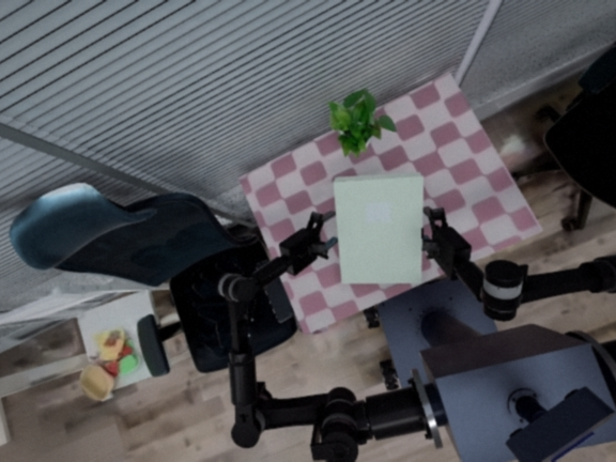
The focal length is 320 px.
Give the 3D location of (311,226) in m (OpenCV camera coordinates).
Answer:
(0.012, -0.014, 0.900)

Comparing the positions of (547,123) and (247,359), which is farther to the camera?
(547,123)

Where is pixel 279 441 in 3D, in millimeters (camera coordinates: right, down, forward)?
(-156, 1178, 1778)

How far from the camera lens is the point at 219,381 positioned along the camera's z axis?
188.4 cm

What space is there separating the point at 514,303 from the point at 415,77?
88.1 cm

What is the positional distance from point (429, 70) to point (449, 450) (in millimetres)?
1791

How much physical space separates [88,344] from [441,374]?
164.6 cm

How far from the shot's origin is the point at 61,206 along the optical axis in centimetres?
77.3

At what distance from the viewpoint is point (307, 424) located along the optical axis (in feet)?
2.735

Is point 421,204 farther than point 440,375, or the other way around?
point 421,204

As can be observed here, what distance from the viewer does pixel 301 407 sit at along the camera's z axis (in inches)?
32.76

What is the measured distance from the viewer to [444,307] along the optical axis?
1.432 metres

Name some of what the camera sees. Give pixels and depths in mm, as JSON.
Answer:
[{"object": "green plant", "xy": [354, 124], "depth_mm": 940}, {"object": "beige container", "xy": [93, 375], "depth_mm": 1537}, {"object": "pale green flat box", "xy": [381, 227], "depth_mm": 896}]

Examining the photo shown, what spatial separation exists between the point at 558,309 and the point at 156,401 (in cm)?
231.4

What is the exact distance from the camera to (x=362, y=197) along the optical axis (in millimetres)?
873

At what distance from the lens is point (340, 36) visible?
78.1cm

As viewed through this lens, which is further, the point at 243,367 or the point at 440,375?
the point at 243,367

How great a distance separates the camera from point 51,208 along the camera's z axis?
0.775 metres
